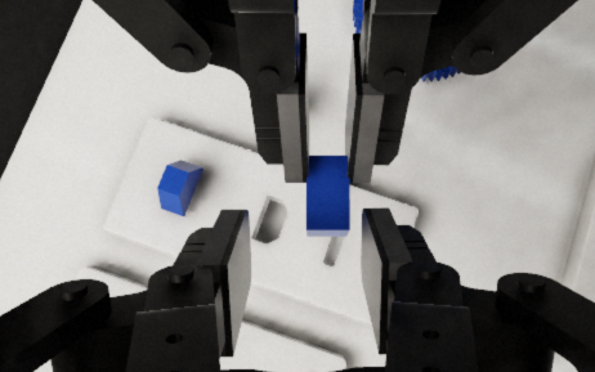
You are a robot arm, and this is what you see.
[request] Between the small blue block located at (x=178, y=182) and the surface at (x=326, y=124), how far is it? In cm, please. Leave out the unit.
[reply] 6.8
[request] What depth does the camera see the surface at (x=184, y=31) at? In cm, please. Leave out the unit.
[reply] 12.1
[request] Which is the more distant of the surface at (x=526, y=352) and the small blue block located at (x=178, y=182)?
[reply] small blue block located at (x=178, y=182)
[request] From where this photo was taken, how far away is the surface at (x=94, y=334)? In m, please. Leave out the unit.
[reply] 0.105
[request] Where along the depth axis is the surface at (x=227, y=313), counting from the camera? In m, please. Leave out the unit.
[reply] 0.123
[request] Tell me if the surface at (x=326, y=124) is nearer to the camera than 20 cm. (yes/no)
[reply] no
